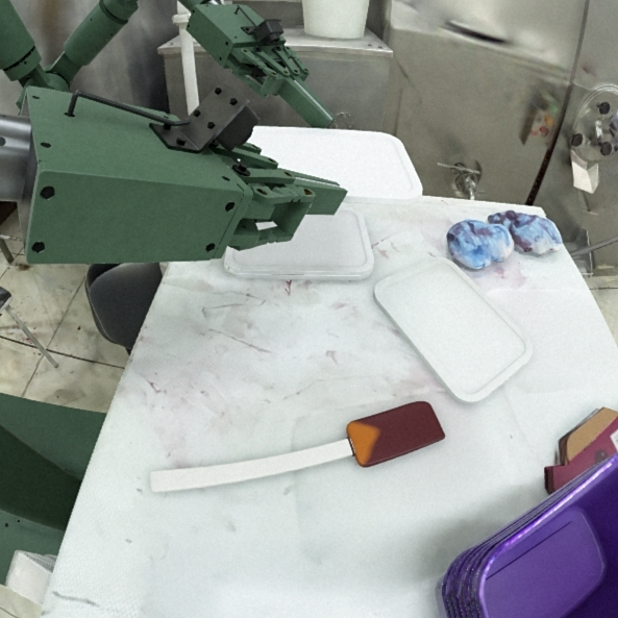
line length the spot at 417,448 to the spatula @ 402,425 - 0.026m.
camera-to-purple tub @ 493,569 distance - 0.207m.
distance between the purple tub @ 493,569 and the spot at 354,136 - 0.420m.
the spot at 529,209 minus the spatula @ 402,425 depth - 0.244m.
camera-nearest of the spot at 116,212 and the spot at 431,130 - The spot at 116,212.
the spot at 271,393 z distance from camera - 0.345m.
range to the spot at 354,136 - 0.371m.
